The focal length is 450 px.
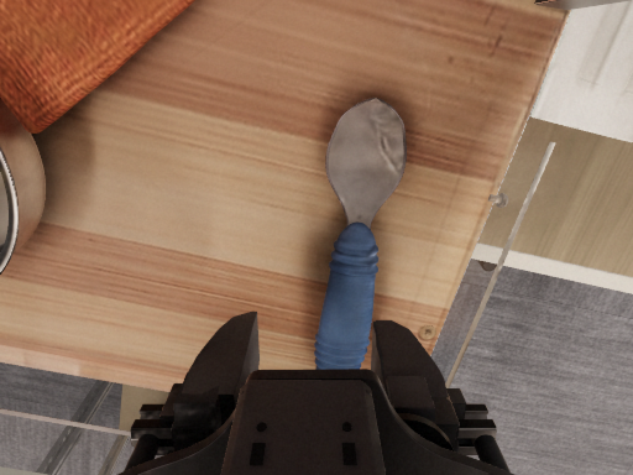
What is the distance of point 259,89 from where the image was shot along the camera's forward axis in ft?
0.54

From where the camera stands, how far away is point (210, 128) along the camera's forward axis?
17.1 cm

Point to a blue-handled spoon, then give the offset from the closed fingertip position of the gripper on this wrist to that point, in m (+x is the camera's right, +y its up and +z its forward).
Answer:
(340, 343), offset (0.011, -0.007, 0.026)

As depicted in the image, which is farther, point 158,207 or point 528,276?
point 528,276

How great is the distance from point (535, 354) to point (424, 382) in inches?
37.17

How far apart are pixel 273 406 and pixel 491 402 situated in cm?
104.1

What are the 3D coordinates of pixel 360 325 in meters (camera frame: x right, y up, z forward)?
(0.018, -0.036, 0.186)

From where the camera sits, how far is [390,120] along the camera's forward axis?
0.16 m

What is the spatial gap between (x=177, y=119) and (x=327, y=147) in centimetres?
5.7

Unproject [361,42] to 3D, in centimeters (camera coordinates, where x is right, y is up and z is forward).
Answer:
(1.6, 6.9, 15.9)

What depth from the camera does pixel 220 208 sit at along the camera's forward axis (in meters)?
0.18

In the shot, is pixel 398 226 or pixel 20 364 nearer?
pixel 398 226

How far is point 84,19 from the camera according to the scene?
5.77 inches

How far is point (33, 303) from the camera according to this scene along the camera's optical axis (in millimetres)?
201

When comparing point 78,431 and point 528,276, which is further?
point 528,276

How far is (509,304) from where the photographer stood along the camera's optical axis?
893 mm

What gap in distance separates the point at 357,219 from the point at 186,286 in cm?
8.1

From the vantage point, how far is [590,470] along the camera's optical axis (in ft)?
3.50
